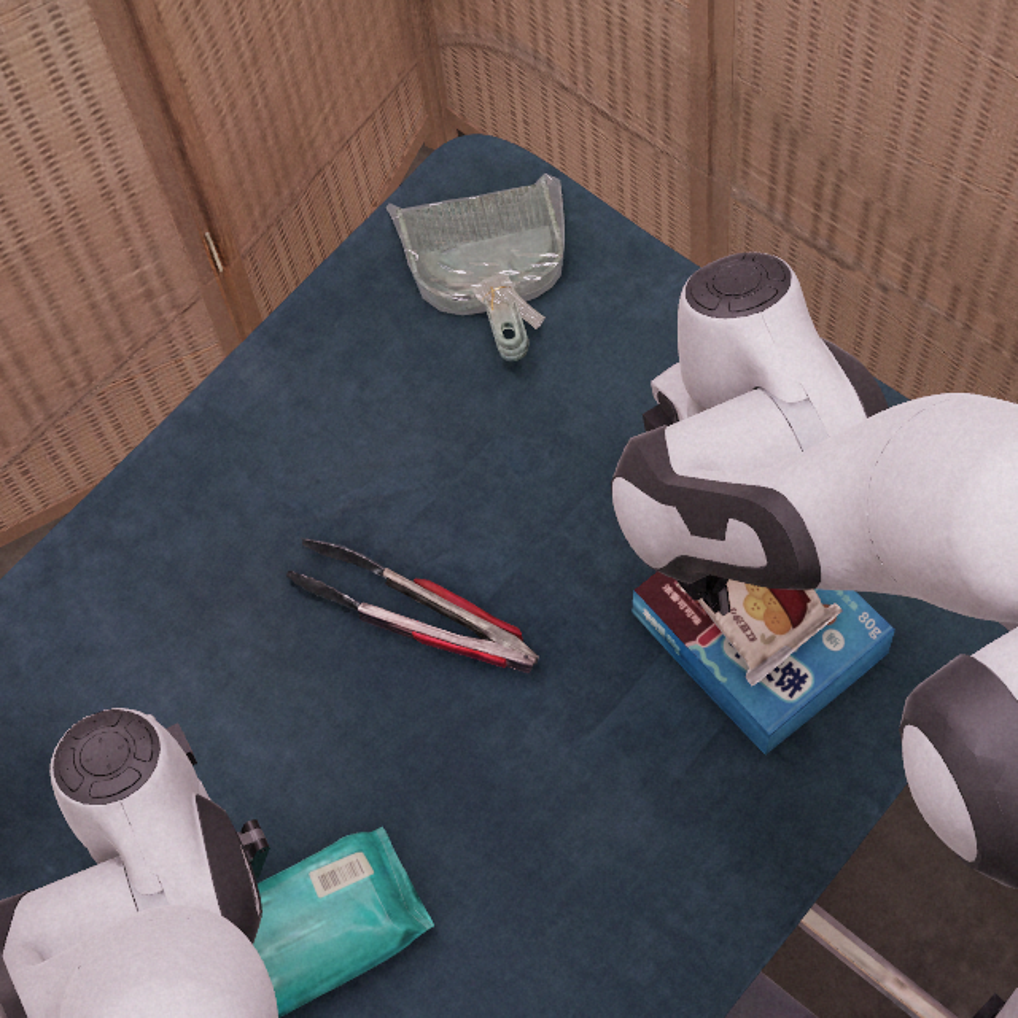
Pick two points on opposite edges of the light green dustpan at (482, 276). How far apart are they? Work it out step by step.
Physical span ≈ 13.4 cm
Opposite edges: (418, 289), (563, 261)
Span in the image = √((563 − 418)² + (289 − 261)²) = 148 px
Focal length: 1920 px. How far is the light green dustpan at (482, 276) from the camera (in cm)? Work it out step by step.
Distance from the camera = focal length × physical span ÷ span in the image = 1920 × 13.4 ÷ 148 = 173.8 cm
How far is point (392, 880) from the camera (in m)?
1.497
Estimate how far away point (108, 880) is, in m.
1.207
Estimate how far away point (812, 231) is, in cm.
226.8
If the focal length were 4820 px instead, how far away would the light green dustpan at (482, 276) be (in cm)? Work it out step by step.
Distance from the camera = focal length × physical span ÷ span in the image = 4820 × 13.4 ÷ 148 = 436.4 cm
